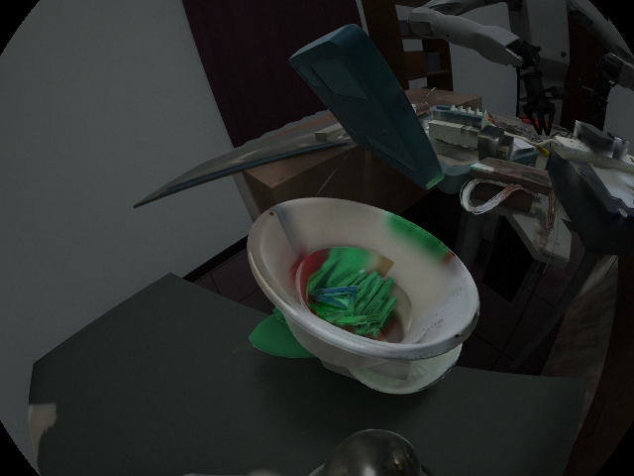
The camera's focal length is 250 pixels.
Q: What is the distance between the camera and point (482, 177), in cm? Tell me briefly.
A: Looking through the camera, point (482, 177) is about 35.6 cm away.
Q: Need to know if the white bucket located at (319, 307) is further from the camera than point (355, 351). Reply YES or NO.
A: YES
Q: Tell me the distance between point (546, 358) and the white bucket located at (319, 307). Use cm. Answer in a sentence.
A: The vector from point (546, 358) to the white bucket located at (319, 307) has a length of 132.9 cm.
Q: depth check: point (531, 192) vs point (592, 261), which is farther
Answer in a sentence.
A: Given point (531, 192) and point (592, 261), the farther one from the lens is point (592, 261).
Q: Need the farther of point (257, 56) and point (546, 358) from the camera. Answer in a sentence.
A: Between point (257, 56) and point (546, 358), the more distant from the lens is point (257, 56).
